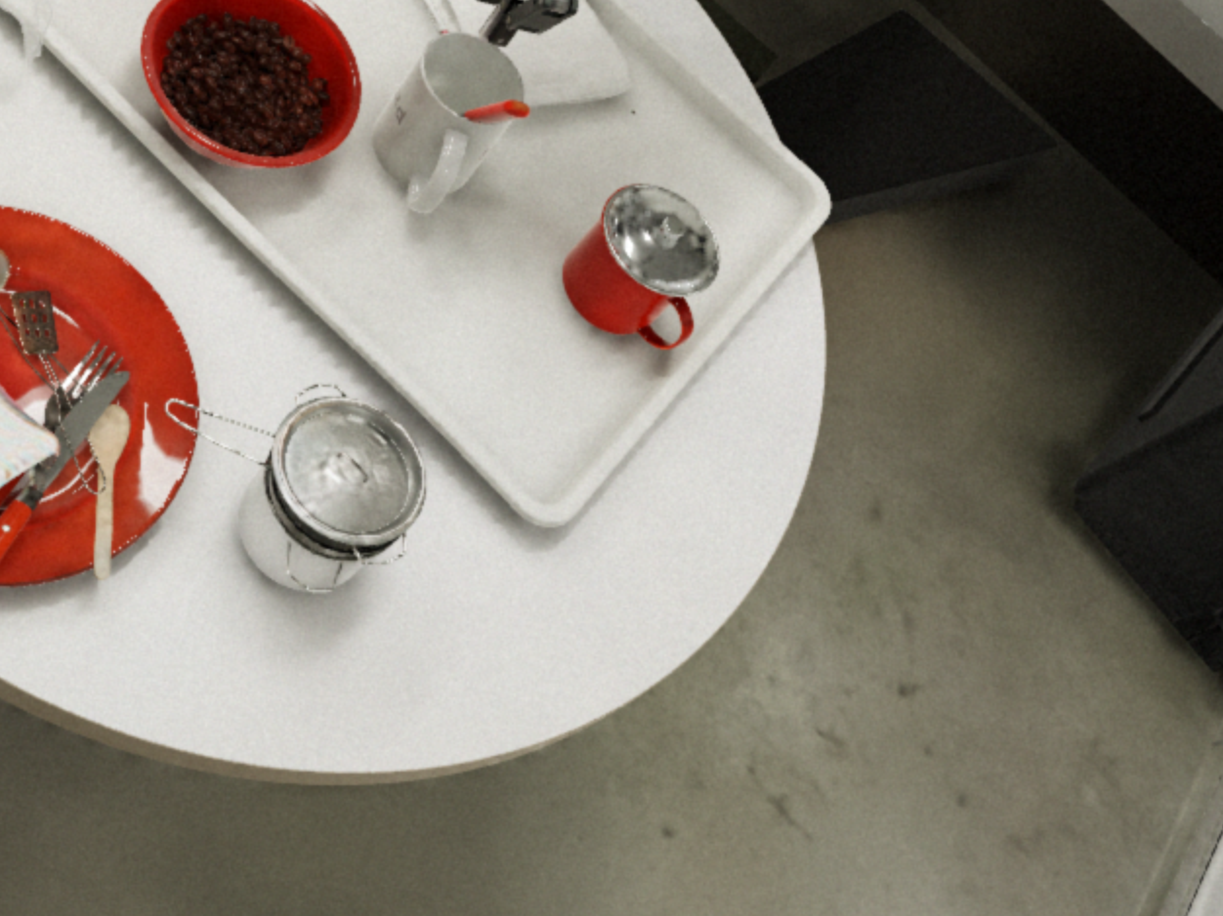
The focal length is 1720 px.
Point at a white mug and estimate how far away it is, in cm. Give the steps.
Location: (426, 147)
Endpoints: (399, 86), (488, 152)
Size in the image = √((488 - 399)² + (152 - 86)²) = 111 px
Actual size ≈ 8.1 cm
Depth = focal length × actual size / size in the image = 1720 × 8.1 / 111 = 125.5 cm
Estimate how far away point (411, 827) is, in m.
1.807
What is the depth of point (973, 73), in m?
2.712
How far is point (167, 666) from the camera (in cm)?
102.5
